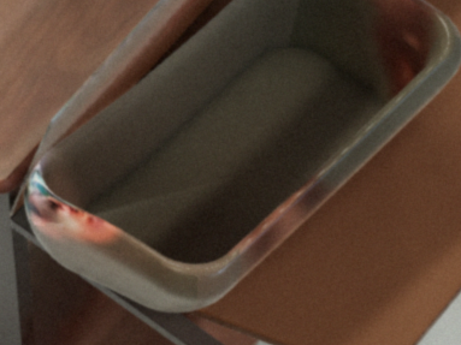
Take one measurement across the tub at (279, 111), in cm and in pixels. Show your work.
True size ~ 22.2 cm
Opposite edges: (173, 52), (316, 209)
Size in pixels = sqrt((316 - 173)**2 + (209 - 52)**2) = 212 px
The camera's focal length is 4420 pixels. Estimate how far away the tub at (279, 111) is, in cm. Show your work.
Depth = focal length * true size / size in pixels = 4420 * 22.2 / 212 = 462.8 cm
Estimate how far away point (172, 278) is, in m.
4.368
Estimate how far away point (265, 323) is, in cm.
451.7
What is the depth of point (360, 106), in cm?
462.9
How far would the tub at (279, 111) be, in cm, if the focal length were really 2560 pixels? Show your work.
Depth = focal length * true size / size in pixels = 2560 * 22.2 / 212 = 268.1 cm
